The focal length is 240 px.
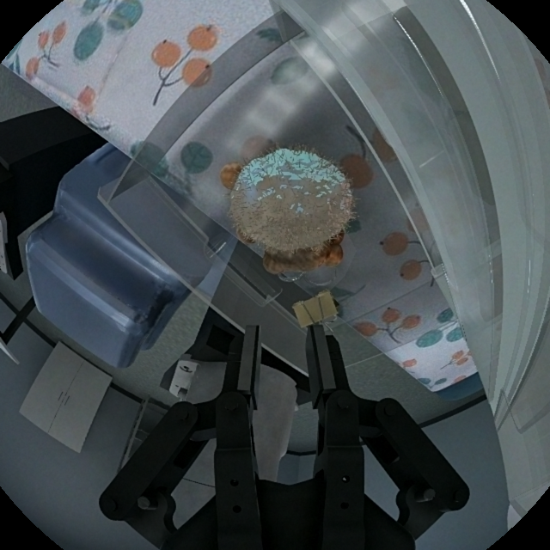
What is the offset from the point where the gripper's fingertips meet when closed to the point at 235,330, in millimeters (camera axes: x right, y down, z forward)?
(-48, 25, 139)

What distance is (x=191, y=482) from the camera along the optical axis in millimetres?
155

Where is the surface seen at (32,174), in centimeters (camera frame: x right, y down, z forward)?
(-34.9, -14.4, 19.3)

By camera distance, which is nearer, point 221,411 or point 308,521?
point 308,521

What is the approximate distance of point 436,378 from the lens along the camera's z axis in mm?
291

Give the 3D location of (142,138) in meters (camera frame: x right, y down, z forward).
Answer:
(-0.095, -0.098, 0.133)

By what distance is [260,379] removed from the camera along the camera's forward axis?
241mm

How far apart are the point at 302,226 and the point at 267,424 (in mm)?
209

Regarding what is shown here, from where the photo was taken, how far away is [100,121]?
0.401 feet

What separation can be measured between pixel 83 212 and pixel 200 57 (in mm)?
242

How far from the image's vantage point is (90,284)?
0.22 meters

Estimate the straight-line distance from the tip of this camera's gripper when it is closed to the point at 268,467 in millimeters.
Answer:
173

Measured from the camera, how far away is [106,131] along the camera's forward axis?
0.13m

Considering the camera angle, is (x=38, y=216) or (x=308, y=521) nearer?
(x=308, y=521)

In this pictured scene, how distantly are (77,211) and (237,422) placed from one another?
0.32m

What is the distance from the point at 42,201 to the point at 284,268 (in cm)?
42.5

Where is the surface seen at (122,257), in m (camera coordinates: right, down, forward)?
(-0.191, -0.022, 0.257)

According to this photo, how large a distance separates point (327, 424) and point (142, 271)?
275 millimetres

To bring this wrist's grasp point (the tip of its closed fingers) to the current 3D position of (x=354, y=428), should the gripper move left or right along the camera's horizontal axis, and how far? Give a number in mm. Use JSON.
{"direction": "right", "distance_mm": 24}

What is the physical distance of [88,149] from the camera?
0.29 meters

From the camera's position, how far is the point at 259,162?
0.333 feet

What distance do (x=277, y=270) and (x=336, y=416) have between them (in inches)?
3.47

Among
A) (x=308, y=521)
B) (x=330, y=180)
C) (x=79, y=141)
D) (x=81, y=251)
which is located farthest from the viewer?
(x=79, y=141)

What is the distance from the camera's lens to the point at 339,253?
14.0cm

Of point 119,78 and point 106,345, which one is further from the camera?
point 106,345

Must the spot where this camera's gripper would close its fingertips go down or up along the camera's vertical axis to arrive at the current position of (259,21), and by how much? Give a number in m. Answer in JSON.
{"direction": "up", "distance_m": 0.183}

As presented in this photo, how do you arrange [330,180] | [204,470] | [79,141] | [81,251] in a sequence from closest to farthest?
[330,180]
[204,470]
[81,251]
[79,141]
